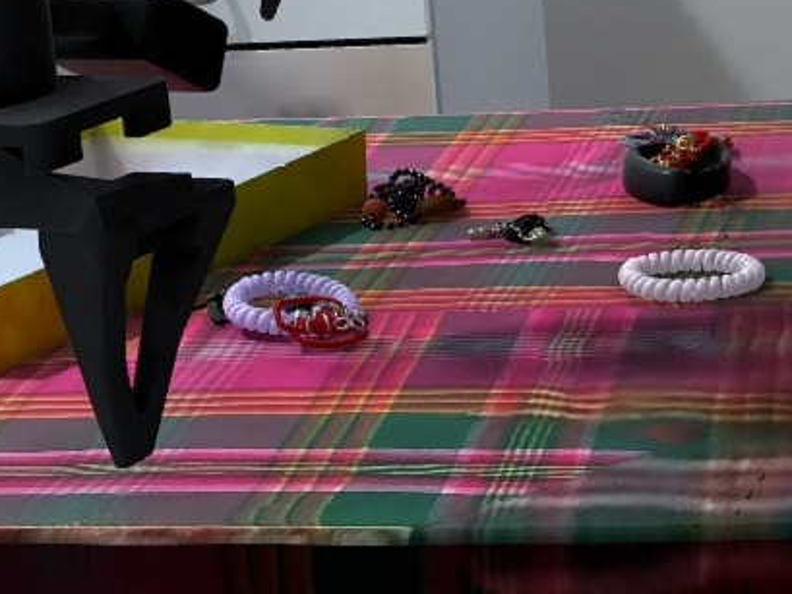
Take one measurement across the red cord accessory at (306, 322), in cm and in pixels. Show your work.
Real size: about 3.4 cm
Edges: (275, 322), (364, 322)
Apparent size = 364 - 275 = 89 px
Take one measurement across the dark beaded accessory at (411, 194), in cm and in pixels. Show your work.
Real size: about 3.8 cm
Edges: (362, 207), (445, 186)
Apparent size = sqrt((445 - 362)^2 + (207 - 186)^2) = 86 px
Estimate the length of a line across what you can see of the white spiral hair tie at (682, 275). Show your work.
Real size: about 5.9 cm
Edges: (617, 275), (764, 275)
Apparent size = 764 - 617 = 147 px
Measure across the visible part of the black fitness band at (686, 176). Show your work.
Real size: about 5.1 cm
Edges: (621, 176), (731, 176)
Apparent size = 731 - 621 = 110 px
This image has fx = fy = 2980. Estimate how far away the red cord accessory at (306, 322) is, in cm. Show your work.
Depth = focal length * real size / apparent size = 2980 * 3.4 / 89 = 113.8 cm
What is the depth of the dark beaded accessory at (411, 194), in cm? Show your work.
Depth = focal length * real size / apparent size = 2980 * 3.8 / 86 = 131.7 cm
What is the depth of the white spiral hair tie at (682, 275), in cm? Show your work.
Depth = focal length * real size / apparent size = 2980 * 5.9 / 147 = 119.6 cm
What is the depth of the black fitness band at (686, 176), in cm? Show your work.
Depth = focal length * real size / apparent size = 2980 * 5.1 / 110 = 138.2 cm
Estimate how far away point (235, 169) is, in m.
1.41
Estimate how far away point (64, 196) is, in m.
0.77
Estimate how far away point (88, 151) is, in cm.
144.2
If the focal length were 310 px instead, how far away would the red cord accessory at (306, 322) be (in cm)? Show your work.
Depth = focal length * real size / apparent size = 310 * 3.4 / 89 = 11.8 cm
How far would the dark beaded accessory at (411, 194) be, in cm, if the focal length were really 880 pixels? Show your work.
Depth = focal length * real size / apparent size = 880 * 3.8 / 86 = 38.9 cm
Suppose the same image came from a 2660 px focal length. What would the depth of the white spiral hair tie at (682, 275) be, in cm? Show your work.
Depth = focal length * real size / apparent size = 2660 * 5.9 / 147 = 106.8 cm
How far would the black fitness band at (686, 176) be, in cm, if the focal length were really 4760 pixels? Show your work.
Depth = focal length * real size / apparent size = 4760 * 5.1 / 110 = 220.7 cm
